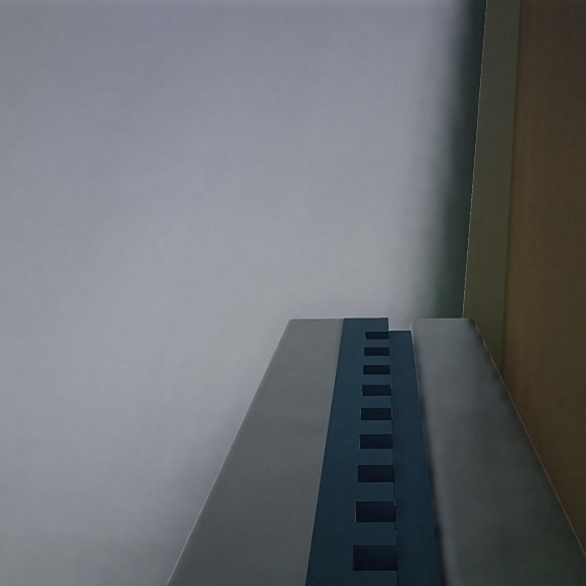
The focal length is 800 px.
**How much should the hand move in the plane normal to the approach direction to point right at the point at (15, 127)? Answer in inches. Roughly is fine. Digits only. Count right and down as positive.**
(-2, -1)

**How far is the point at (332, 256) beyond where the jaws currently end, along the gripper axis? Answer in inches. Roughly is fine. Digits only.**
2

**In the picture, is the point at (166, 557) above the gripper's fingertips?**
no

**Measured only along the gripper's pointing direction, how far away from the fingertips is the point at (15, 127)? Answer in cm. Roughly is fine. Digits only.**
5

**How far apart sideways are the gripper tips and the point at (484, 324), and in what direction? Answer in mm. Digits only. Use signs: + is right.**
+11

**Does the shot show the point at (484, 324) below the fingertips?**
no

